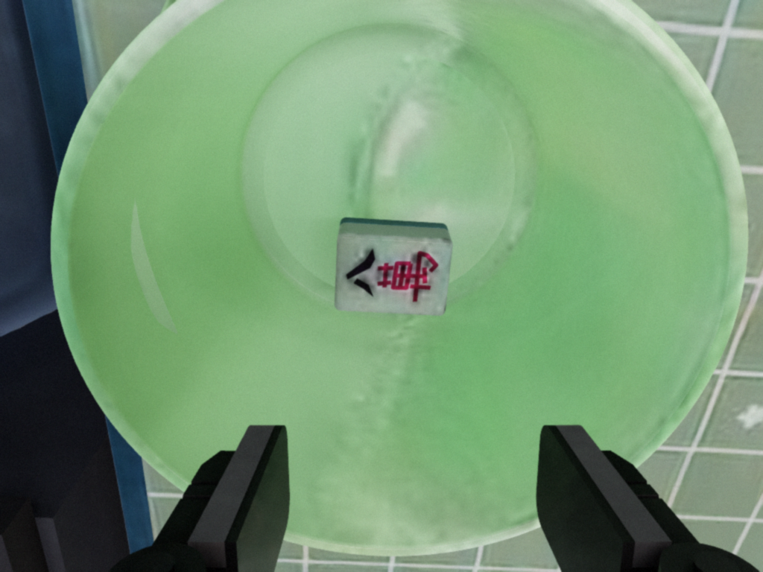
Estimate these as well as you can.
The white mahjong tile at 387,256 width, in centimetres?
approximately 4.4 cm
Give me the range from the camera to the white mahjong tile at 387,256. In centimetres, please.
approximately 20.9 cm
